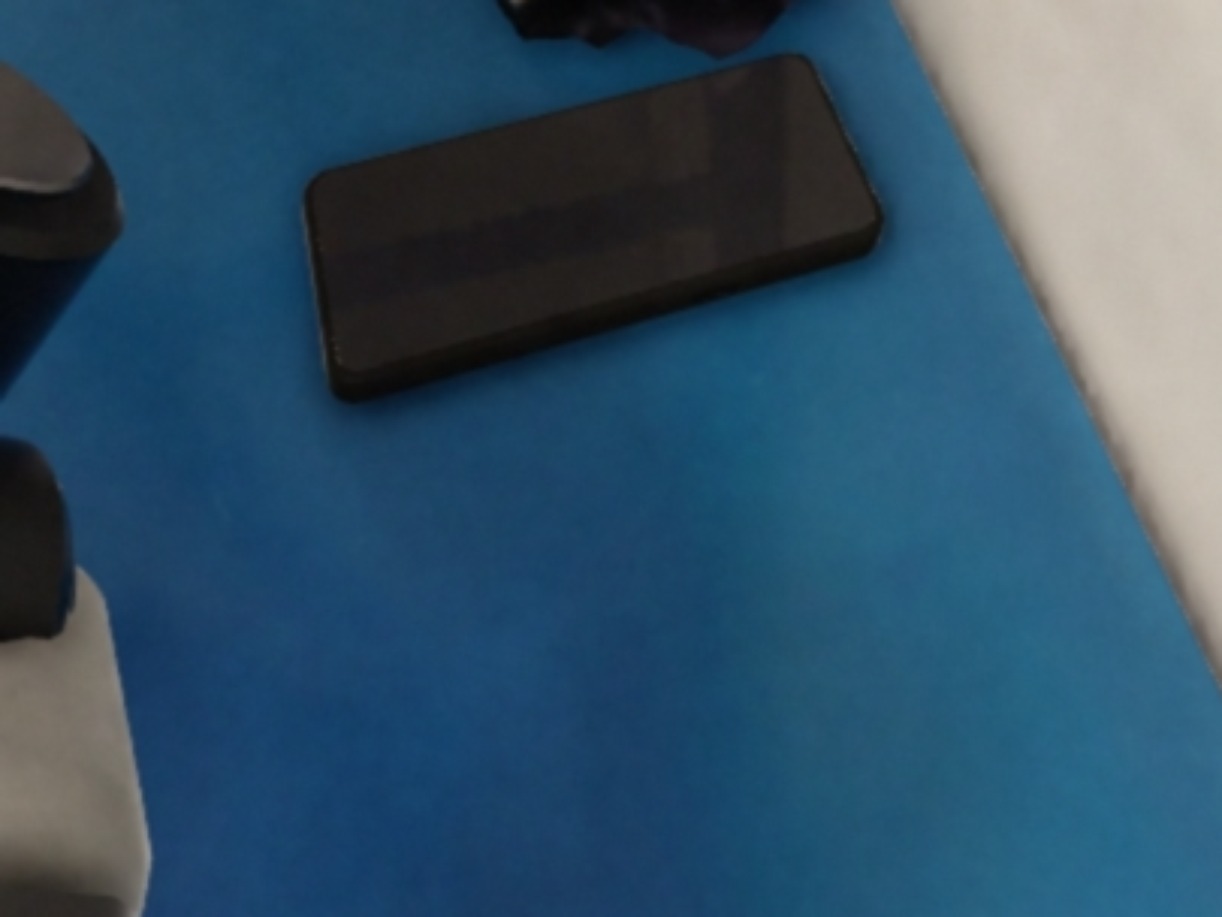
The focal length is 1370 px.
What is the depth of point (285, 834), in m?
0.312
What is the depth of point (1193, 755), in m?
0.322
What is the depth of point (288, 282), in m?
0.405
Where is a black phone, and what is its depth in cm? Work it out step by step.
Pixel: (583, 179)
Opposite edges: (314, 294), (850, 141)
Apparent span = sqrt((850 - 314)^2 + (294 - 141)^2) = 557 px
True span: about 16.6 cm
Distance from the camera = focal length * true span / apparent span = 1370 * 16.6 / 557 = 40.8 cm
